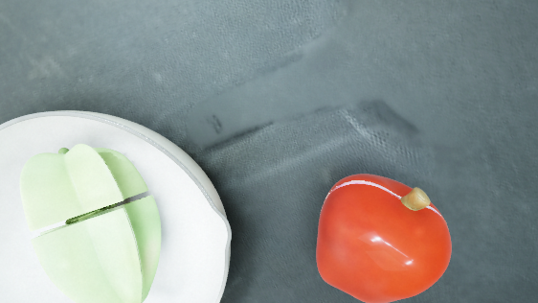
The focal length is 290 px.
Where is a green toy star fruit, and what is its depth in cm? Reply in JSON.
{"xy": [53, 195], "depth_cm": 11.1}
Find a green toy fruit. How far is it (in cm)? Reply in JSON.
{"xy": [113, 264], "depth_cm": 11.8}
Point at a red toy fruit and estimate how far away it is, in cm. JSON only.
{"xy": [361, 219], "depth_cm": 10.8}
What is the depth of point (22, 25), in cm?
13.1
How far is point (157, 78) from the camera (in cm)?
13.7
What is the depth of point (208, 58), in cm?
13.6
